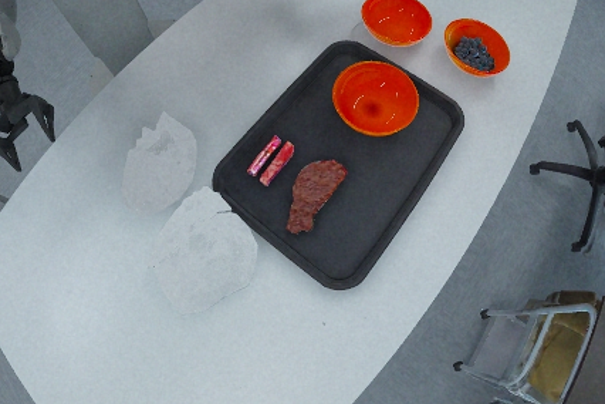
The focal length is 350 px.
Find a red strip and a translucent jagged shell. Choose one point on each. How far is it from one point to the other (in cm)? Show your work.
Red strip: at (270, 172), depth ≈ 59.5 cm
Translucent jagged shell: at (148, 167), depth ≈ 55.9 cm
Difference in the image plane ≈ 20.9 cm
Depth difference = 59.5 - 55.9 = 3.6 cm
Distance = √(difference in the image plane² + depth difference²) = √(20.9² + 3.6²) = 21.2 cm
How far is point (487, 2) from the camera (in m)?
0.772
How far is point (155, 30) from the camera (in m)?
1.223
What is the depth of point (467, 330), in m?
1.189
